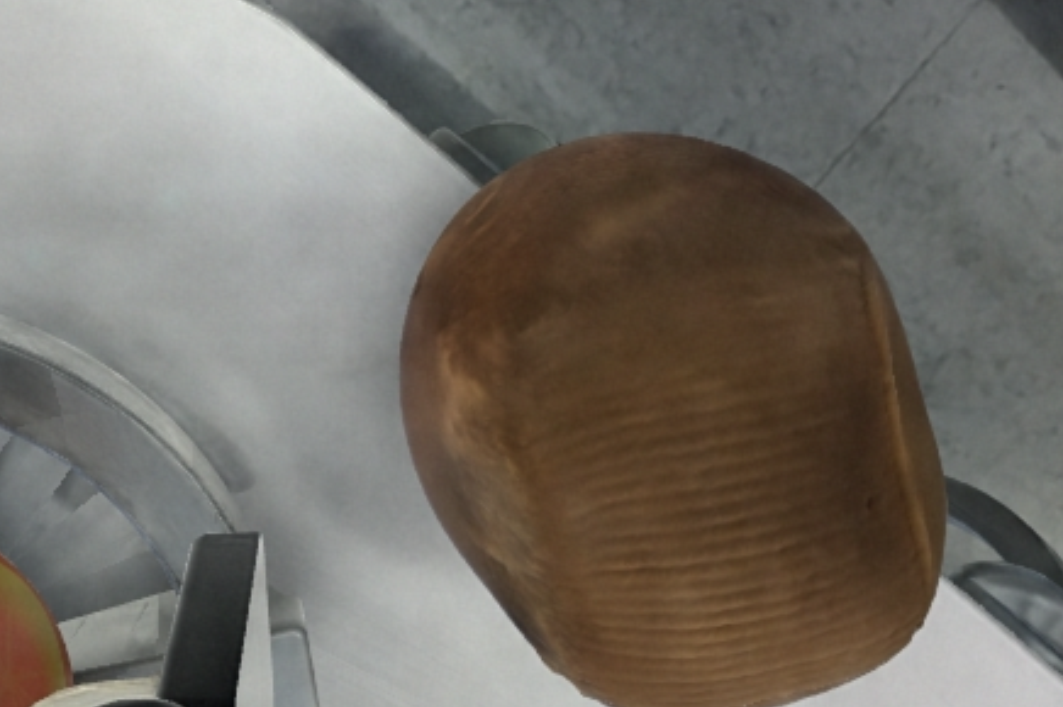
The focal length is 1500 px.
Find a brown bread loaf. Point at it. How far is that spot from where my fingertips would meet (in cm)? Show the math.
Where the fingertips would meet: at (647, 548), depth ≈ 17.0 cm
Brown bread loaf: at (605, 379), depth ≈ 17.7 cm
Ahead = object depth - fingertip depth = 17.7 - 17.0 = 0.7 cm
Right of the fingertips ≈ -0.4 cm
Down from the fingertips ≈ -2.0 cm
Distance = √(ahead² + right² + down²) = √(0.7² + (-0.4)² + (-2.0)²) = 2.2 cm
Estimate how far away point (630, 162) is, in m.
0.191
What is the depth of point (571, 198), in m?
0.188
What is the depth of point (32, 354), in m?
0.223
